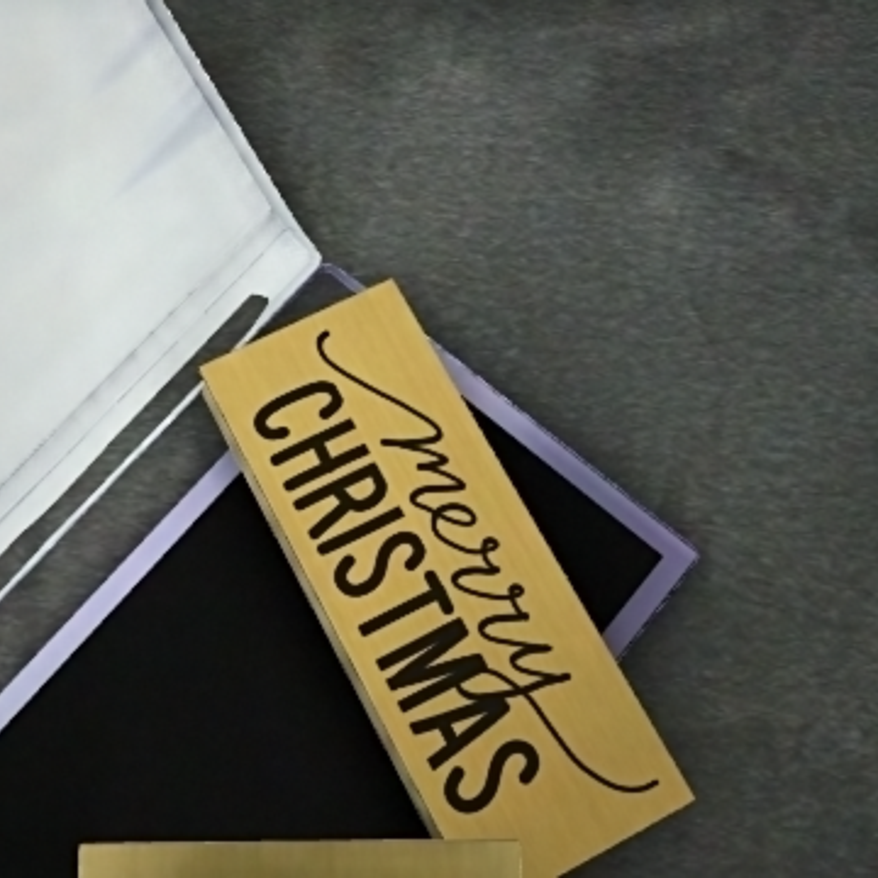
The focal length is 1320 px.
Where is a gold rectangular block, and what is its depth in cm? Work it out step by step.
Pixel: (367, 486)
Edges: (283, 327), (587, 860)
Span in the image = √((587 - 283)² + (860 - 327)²) = 614 px
Real span ≈ 13.5 cm
Depth = focal length × real span / span in the image = 1320 × 13.5 / 614 = 29.0 cm
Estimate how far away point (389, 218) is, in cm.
35.4
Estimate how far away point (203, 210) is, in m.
0.328
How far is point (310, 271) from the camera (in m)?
0.345
